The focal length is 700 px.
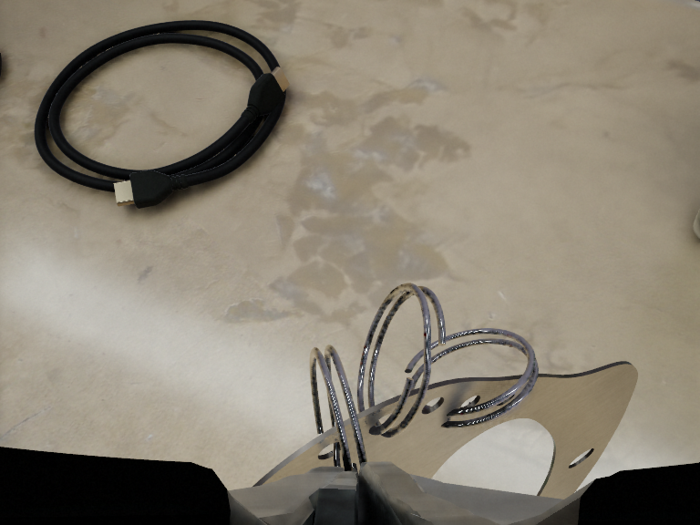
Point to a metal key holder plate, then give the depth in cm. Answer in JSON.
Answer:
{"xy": [565, 414], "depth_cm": 14.5}

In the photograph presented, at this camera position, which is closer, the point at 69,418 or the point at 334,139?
the point at 69,418

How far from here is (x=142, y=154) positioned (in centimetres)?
42.2

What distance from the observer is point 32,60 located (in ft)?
1.578

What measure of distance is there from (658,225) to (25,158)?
368mm

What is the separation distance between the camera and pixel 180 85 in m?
0.455

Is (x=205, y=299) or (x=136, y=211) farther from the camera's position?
(x=136, y=211)

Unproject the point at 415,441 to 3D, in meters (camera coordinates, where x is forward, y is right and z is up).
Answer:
(0.114, 0.011, -0.029)

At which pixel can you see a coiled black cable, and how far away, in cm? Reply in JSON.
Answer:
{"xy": [262, 97], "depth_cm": 41.8}

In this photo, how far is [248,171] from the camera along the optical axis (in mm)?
408

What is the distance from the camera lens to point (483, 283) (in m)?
0.353

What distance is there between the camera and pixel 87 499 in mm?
20

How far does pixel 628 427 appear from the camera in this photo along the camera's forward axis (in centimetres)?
30.6

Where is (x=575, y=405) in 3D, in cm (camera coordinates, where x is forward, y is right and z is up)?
(14.4, 4.6, -2.9)

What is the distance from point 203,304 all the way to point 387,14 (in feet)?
0.821

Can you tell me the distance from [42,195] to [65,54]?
0.422 ft

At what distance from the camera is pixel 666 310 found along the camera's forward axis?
337mm

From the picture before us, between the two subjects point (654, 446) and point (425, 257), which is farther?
point (425, 257)

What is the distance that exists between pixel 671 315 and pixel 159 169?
0.282 m
